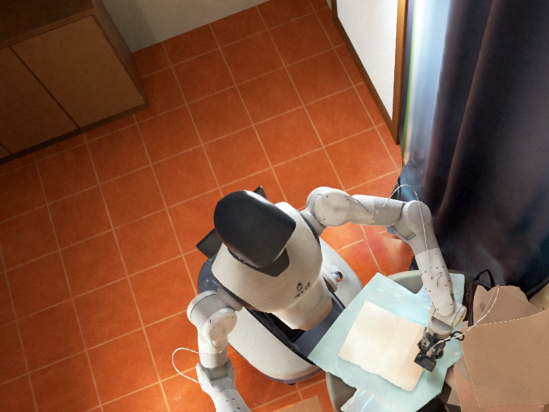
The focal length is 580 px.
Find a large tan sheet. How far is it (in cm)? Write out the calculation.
Position in the image: (506, 356)
Endpoints: (506, 321), (525, 406)
Apparent size = sqrt((525 - 506)^2 + (406 - 321)^2) = 87 px
True size ≈ 28.6 cm
Distance from the camera = focal length * true size / apparent size = 580 * 28.6 / 87 = 190.7 cm
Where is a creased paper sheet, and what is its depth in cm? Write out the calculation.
Position in the image: (390, 346)
Endpoints: (375, 373), (402, 318)
Apparent size = sqrt((402 - 375)^2 + (373 - 318)^2) = 61 px
True size ≈ 21.9 cm
Distance from the camera = focal length * true size / apparent size = 580 * 21.9 / 61 = 208.2 cm
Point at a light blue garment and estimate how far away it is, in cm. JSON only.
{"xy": [392, 406], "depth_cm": 197.3}
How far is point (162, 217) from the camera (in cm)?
307.3
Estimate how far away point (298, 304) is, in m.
1.943
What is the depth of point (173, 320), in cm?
287.9
